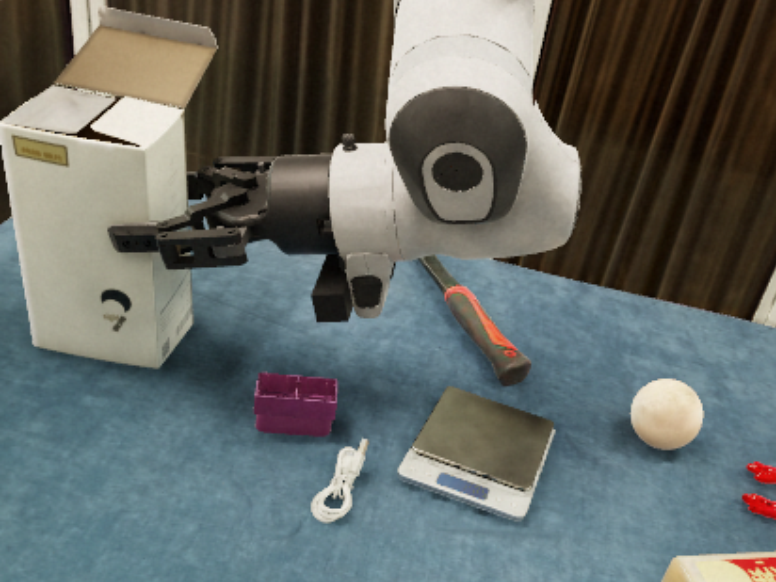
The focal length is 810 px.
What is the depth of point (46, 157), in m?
0.56
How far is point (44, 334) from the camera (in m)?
0.66
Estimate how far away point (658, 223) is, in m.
1.11
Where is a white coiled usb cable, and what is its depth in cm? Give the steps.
Location: (349, 462)
Opposite edges: (322, 521), (367, 441)
Apparent span = √((367 − 322)² + (521 − 441)²) = 92 px
Physical span ≈ 7.0 cm
Depth = focal length × physical span ÷ apparent span = 810 × 7.0 ÷ 92 = 61.6 cm
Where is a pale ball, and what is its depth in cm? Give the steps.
Location: (675, 409)
Opposite edges: (631, 414), (702, 414)
Apparent span = 702 − 631 = 71 px
Physical span ≈ 6.1 cm
Depth = focal length × physical span ÷ apparent span = 810 × 6.1 ÷ 71 = 69.6 cm
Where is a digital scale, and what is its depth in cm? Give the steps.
Location: (462, 454)
Opposite edges: (420, 431), (540, 473)
Apparent span = √((540 − 420)² + (473 − 431)²) = 127 px
Physical span ≈ 10.2 cm
Depth = focal length × physical span ÷ apparent span = 810 × 10.2 ÷ 127 = 65.1 cm
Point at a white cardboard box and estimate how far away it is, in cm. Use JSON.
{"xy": [123, 166], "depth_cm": 56.3}
